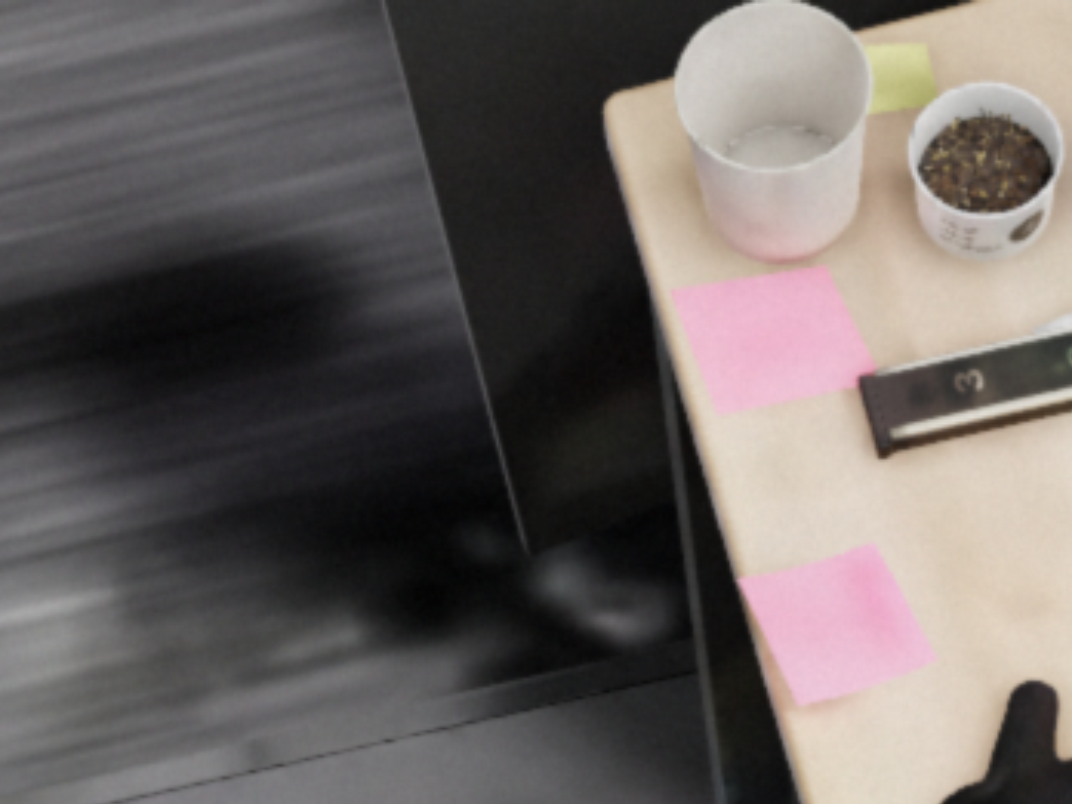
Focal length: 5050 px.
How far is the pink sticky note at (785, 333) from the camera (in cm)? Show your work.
Physical span ≈ 8.5 cm
Edges: (693, 353), (852, 319)
Span in pixels = √((852 − 693)² + (353 − 319)²) = 163 px
Distance = focal length × physical span ÷ span in pixels = 5050 × 8.5 ÷ 163 = 263.3 cm
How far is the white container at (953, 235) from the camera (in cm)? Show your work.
Physical span ≈ 9.3 cm
Edges: (985, 83), (985, 261)
Span in pixels = 261 − 83 = 178 px
Distance = focal length × physical span ÷ span in pixels = 5050 × 9.3 ÷ 178 = 263.8 cm
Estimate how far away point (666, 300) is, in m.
2.651
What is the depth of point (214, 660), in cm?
371.5
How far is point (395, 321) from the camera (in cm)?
382.9
